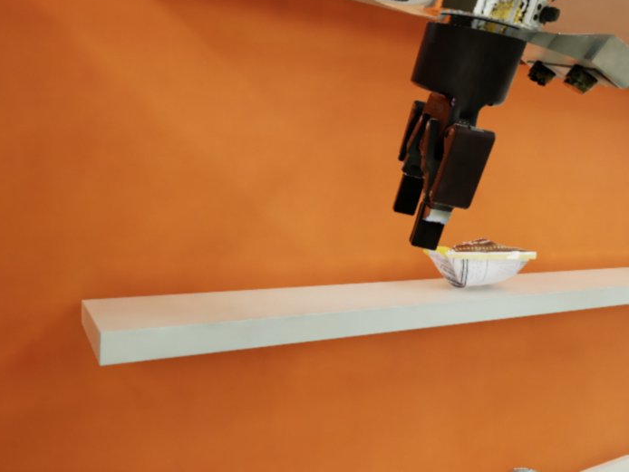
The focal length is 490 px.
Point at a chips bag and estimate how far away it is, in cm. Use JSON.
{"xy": [472, 263], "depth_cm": 62.5}
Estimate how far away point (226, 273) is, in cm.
62.1
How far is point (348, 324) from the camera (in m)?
0.470
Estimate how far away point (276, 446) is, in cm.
65.8
